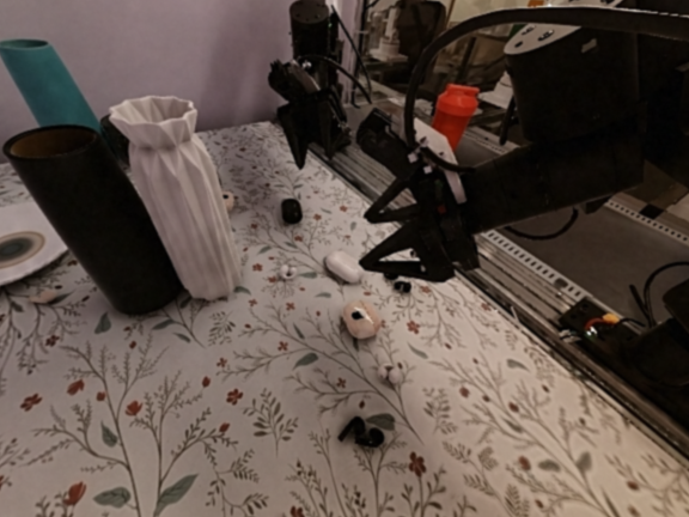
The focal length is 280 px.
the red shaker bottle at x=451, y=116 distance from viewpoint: 69.4 cm
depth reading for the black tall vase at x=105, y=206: 25.7 cm
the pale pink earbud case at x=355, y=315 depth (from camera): 37.1 cm
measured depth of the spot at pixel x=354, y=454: 28.1 cm
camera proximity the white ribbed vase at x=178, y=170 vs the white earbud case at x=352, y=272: The white ribbed vase
